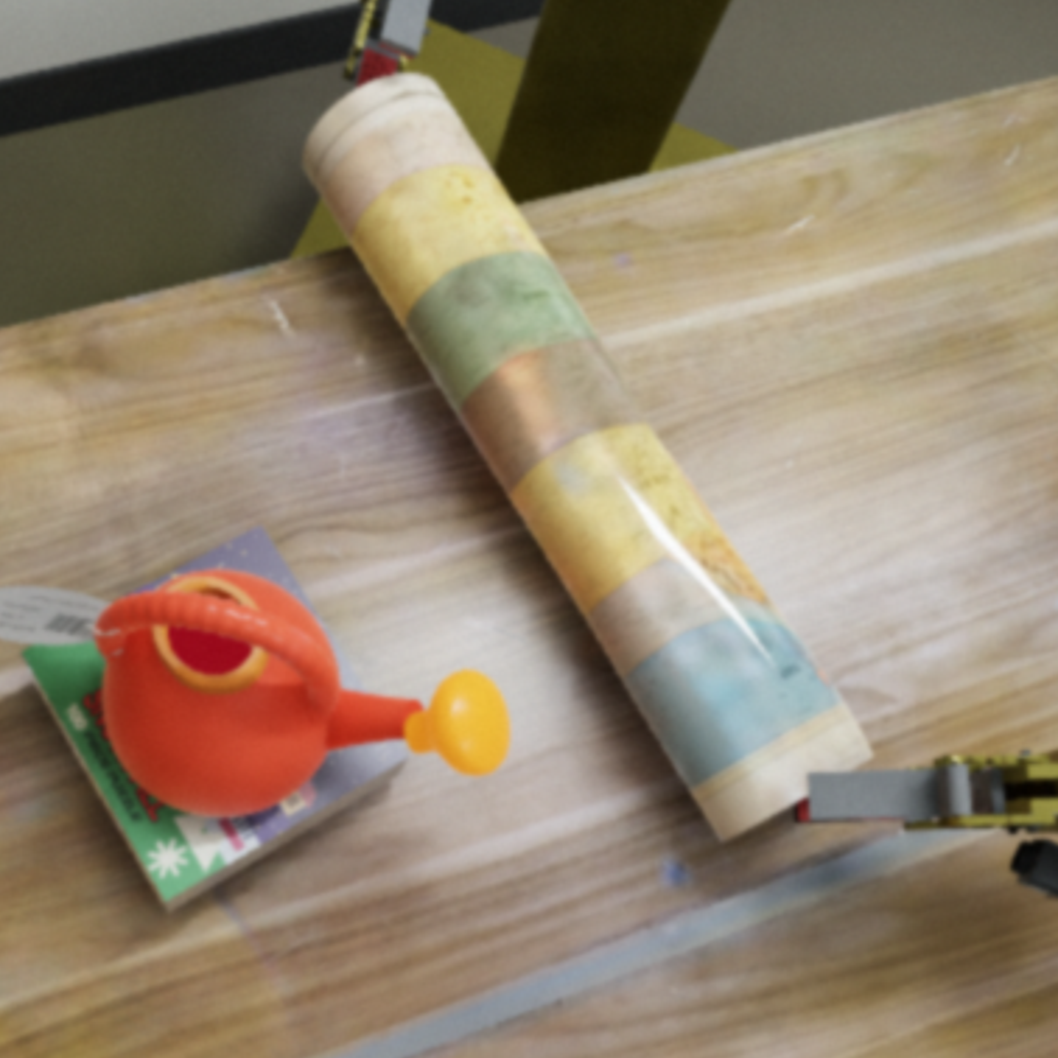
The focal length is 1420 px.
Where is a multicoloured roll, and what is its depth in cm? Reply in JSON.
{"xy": [480, 345], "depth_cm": 80.3}
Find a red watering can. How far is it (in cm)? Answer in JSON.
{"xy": [174, 681], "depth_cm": 66.7}
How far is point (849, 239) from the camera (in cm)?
95.9
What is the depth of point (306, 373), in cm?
88.6
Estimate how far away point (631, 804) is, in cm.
82.3
